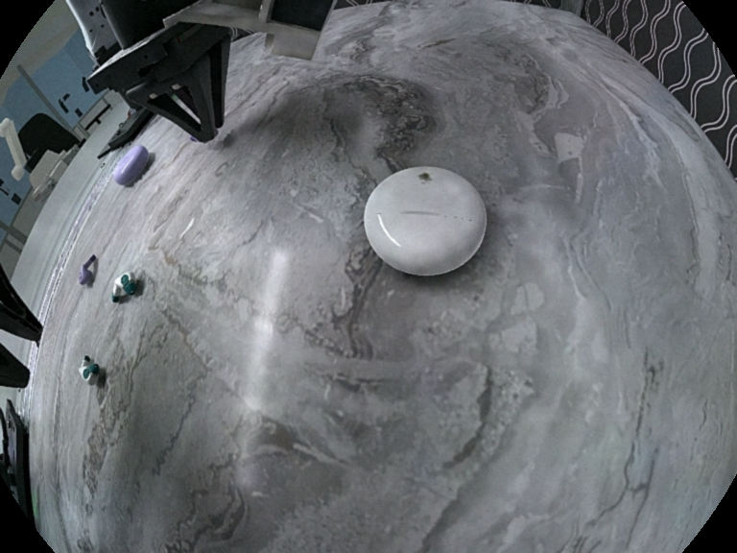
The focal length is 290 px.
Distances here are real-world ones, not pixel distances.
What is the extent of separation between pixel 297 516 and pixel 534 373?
10.5cm

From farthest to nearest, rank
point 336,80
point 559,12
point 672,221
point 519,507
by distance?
point 559,12
point 336,80
point 672,221
point 519,507

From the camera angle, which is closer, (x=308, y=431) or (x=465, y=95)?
(x=308, y=431)

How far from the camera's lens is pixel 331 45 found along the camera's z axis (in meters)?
0.258

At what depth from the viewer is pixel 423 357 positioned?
101 millimetres

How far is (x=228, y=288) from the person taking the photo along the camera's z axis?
13.2 cm

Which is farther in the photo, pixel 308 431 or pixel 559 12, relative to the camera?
pixel 559 12

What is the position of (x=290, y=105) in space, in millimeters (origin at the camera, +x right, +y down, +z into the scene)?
(-64, -140, 201)

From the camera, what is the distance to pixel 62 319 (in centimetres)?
16.4

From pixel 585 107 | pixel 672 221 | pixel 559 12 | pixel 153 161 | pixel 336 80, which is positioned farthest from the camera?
pixel 559 12

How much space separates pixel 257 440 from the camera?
0.321 feet

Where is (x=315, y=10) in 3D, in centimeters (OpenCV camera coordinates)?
(-2.7, -13.4, 9.9)

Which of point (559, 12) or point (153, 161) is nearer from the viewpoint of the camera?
point (153, 161)

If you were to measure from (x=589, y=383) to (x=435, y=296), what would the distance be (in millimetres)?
73

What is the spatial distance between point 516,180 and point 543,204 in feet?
0.062

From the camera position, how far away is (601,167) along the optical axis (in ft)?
0.398

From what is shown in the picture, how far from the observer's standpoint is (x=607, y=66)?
173 millimetres

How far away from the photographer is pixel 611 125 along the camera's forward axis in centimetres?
13.5

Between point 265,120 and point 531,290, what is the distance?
0.219 metres

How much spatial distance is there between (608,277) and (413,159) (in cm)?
11.5

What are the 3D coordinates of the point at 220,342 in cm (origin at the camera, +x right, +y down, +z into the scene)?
(-6.9, 3.1, 12.0)

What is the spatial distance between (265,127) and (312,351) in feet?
0.580

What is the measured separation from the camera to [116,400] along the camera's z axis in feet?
0.383
